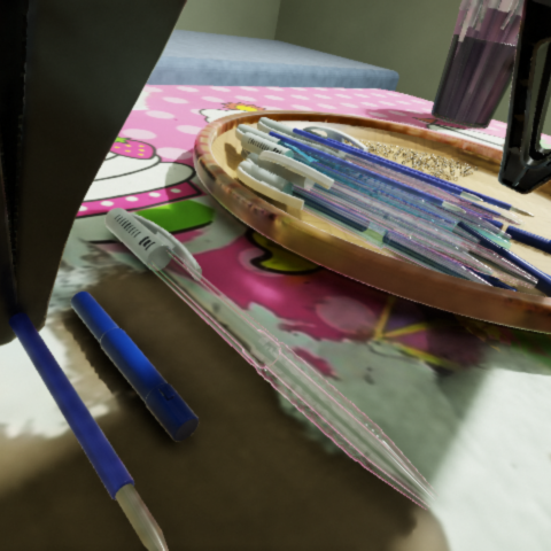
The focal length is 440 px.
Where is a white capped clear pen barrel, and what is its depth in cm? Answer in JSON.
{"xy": [233, 323], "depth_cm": 12.5}
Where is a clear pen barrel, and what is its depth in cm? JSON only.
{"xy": [450, 242], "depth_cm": 17.7}
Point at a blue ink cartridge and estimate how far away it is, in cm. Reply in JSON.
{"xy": [494, 202], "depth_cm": 21.7}
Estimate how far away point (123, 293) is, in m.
0.144
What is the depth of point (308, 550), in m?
0.085
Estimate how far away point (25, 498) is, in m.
0.085
